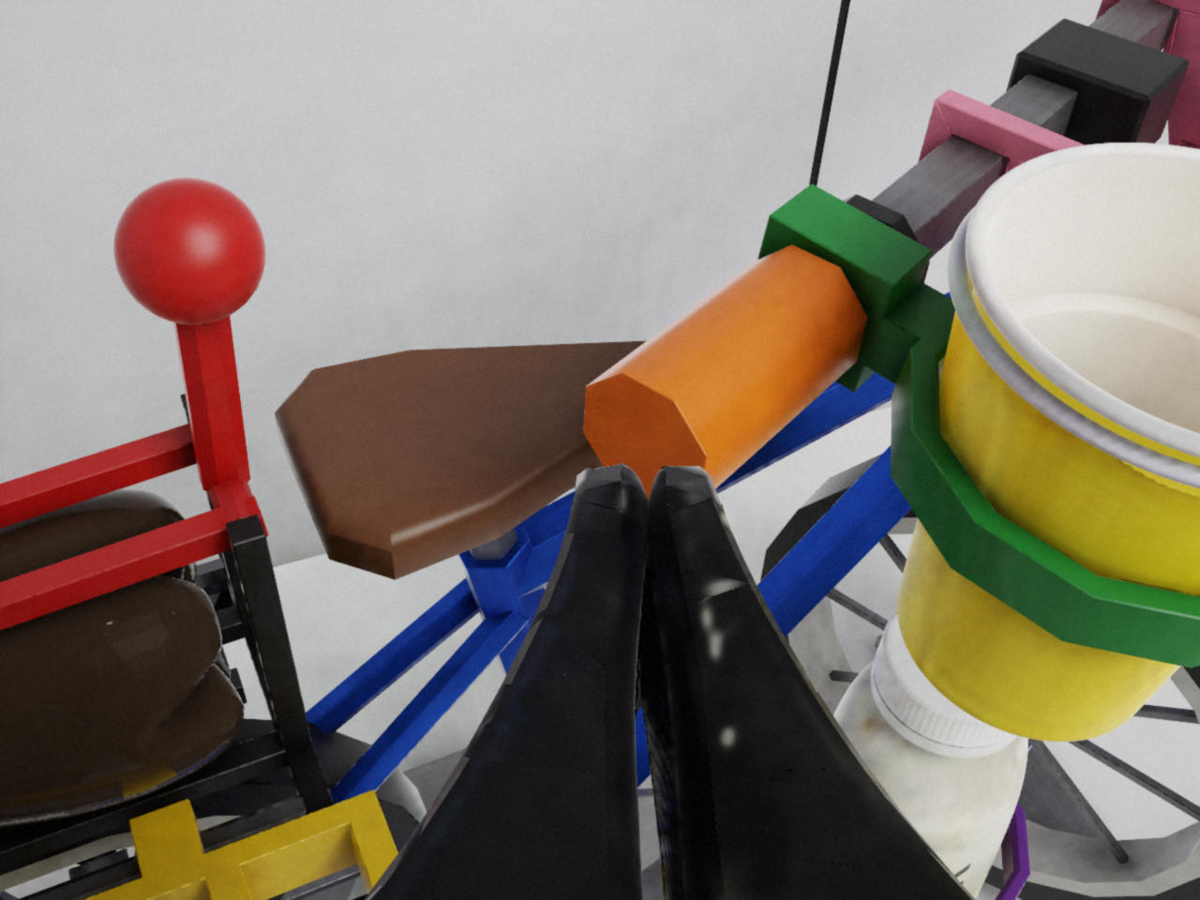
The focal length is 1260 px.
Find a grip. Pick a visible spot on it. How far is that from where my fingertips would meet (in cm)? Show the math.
Where the fingertips would meet: at (642, 530), depth ~ 13.5 cm
Grip: at (789, 353), depth ~ 20.5 cm
Ahead = object depth - fingertip depth = 20.5 - 13.5 = 7.0 cm
Right of the fingertips ~ 2.6 cm
Down from the fingertips ~ -2.4 cm
Distance = sqrt(ahead**2 + right**2 + down**2) = sqrt(7.0**2 + 2.6**2 + (-2.4)**2) = 7.8 cm
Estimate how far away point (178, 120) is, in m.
0.413
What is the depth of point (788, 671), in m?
0.103
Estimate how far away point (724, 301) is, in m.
0.207
